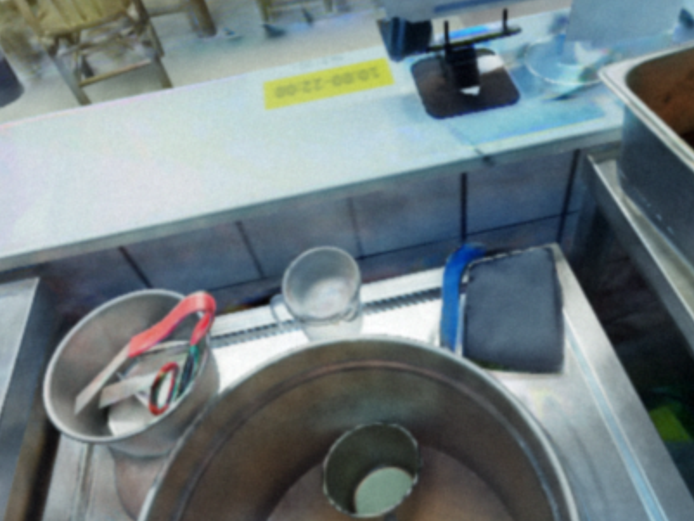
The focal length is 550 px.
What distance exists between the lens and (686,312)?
0.522m

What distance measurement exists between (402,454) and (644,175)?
20.29 inches

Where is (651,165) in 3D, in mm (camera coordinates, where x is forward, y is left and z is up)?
(533, -306, 95)

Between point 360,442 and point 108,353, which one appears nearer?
point 108,353

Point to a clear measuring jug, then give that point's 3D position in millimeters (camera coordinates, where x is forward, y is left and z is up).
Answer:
[308,284], at (656, 44, -28)

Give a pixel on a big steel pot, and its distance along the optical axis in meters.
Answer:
[277,411], 0.705 meters

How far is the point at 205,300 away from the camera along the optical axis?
563 millimetres

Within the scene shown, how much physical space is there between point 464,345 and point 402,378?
9.9 cm

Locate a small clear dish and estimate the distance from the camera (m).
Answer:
(565,78), 0.712 m

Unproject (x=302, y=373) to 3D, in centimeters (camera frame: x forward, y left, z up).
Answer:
(68.4, 5.4, -13.7)

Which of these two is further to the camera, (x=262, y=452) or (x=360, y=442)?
(x=360, y=442)

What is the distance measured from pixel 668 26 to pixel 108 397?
81.9cm

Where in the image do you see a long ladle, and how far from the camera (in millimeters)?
[362, 488], 834 millimeters

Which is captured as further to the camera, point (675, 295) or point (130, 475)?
point (130, 475)

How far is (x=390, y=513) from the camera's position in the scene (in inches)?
28.30

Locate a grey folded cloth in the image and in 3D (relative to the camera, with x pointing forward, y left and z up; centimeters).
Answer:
[506,315], at (64.9, -19.0, -6.6)

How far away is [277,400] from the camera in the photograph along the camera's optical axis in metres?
0.689

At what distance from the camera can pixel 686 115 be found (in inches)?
23.71

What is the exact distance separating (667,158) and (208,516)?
0.633 m

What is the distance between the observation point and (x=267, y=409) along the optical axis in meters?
0.688

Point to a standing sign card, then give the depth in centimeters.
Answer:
(630, 9), 64.9 centimeters

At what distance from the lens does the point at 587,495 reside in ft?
1.774

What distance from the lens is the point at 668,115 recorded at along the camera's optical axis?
596 millimetres
